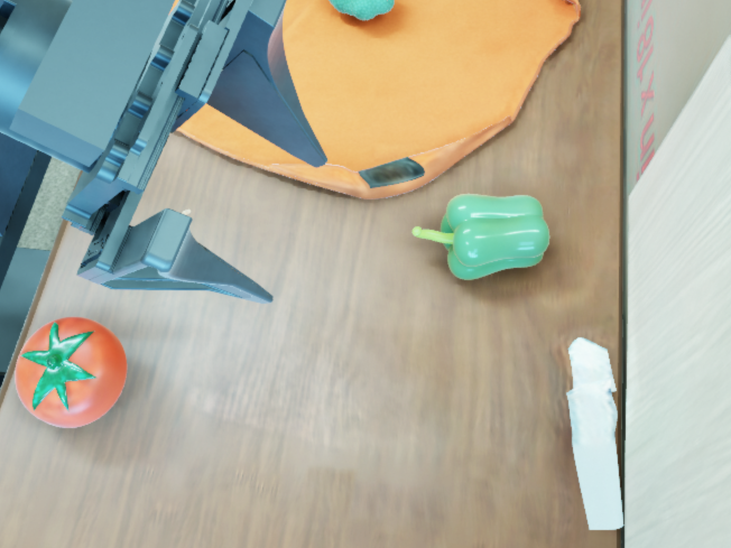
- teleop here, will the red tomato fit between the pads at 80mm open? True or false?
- true
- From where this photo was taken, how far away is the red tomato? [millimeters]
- approx. 453mm
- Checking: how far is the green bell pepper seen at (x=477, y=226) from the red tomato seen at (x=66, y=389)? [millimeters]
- approx. 234mm
